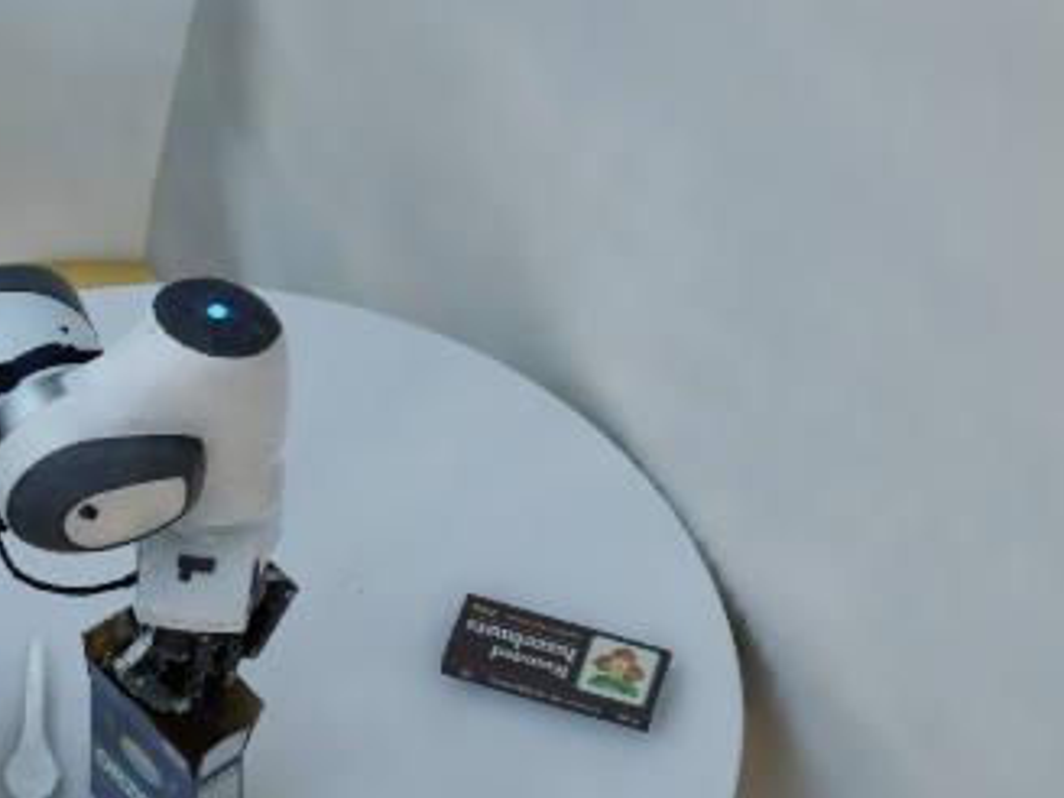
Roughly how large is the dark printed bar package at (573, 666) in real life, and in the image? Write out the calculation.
Real size ≈ 15.5 cm
Edge pixels: (451, 632), (661, 692)
Size in pixels = √((661 − 451)² + (692 − 632)²) = 218 px
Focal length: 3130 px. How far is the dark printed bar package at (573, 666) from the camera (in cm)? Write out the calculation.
Depth = focal length × real size / size in pixels = 3130 × 15.5 / 218 = 222.5 cm
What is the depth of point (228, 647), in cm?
192.5
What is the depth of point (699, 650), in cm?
228.7
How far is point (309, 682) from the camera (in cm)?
219.7
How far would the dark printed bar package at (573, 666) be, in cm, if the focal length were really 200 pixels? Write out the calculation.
Depth = focal length × real size / size in pixels = 200 × 15.5 / 218 = 14.2 cm
